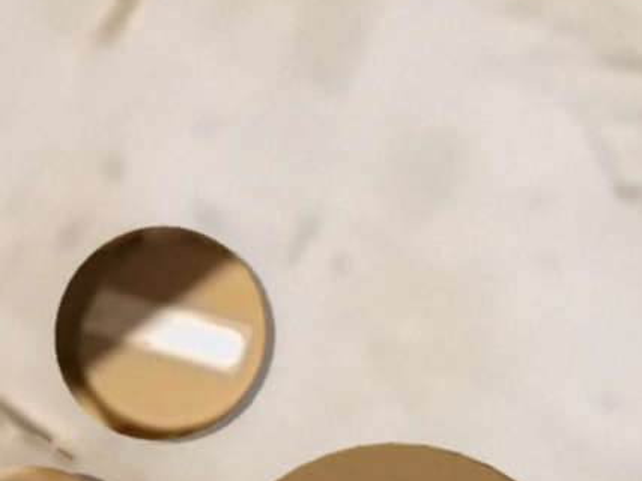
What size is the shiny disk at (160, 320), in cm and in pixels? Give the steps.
Actual span: about 5.5 cm
Edges: (160, 225), (160, 440)
Span in pixels = 440 - 225 = 215 px
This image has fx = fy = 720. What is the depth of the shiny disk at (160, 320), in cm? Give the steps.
Distance = focal length * actual span / span in pixels = 720 * 5.5 / 215 = 18.4 cm
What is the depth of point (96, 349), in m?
0.184
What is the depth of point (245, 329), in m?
0.183
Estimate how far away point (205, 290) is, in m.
0.184
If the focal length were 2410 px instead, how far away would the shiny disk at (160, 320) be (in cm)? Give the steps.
Distance = focal length * actual span / span in pixels = 2410 * 5.5 / 215 = 61.7 cm
